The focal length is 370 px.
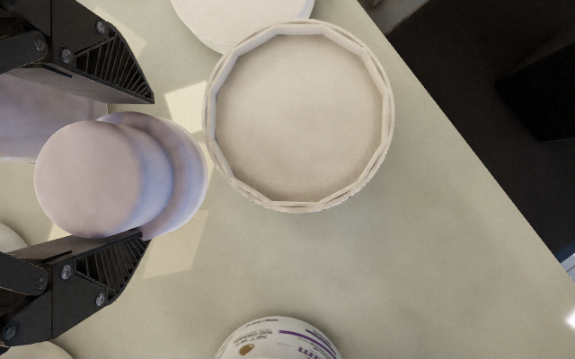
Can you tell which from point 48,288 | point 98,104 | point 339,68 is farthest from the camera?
point 98,104

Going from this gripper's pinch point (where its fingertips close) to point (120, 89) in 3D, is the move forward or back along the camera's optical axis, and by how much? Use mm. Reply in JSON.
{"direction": "back", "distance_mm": 39}

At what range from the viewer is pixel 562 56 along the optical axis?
517 mm

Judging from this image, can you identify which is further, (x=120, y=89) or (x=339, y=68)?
(x=339, y=68)

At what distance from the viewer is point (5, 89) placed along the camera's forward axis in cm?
18.7

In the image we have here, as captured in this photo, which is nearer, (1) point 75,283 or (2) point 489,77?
(1) point 75,283

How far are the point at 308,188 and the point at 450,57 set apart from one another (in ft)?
2.16

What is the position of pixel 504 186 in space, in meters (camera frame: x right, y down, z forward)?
(0.419, 0.013, 0.719)

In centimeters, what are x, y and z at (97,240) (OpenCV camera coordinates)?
(-7.6, 2.5, 14.9)

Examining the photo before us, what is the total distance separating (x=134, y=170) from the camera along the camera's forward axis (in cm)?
14.2

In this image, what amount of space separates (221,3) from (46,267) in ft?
0.65

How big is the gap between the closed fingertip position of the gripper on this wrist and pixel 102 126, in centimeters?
5.2

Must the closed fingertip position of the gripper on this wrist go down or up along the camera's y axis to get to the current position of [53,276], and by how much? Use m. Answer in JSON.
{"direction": "down", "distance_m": 0.031}

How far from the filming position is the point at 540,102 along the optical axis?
0.63 metres

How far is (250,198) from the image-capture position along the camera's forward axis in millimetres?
185

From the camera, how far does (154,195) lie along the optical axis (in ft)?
0.50

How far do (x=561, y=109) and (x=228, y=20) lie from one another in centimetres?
58.7

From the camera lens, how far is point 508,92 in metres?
0.69

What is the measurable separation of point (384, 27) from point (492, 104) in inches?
15.94

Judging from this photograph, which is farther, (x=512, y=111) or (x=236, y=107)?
(x=512, y=111)

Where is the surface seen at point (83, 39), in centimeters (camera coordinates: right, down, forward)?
(-7.0, -4.8, 12.7)

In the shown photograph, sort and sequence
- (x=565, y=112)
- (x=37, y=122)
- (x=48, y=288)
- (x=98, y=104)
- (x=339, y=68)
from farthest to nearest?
(x=565, y=112) → (x=98, y=104) → (x=37, y=122) → (x=339, y=68) → (x=48, y=288)

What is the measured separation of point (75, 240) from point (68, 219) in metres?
0.01

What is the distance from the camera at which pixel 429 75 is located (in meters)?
0.73

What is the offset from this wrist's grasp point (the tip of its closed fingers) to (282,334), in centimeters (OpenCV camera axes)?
(7.4, 10.1, 4.9)

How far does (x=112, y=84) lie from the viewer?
146 millimetres

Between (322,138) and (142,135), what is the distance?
86mm
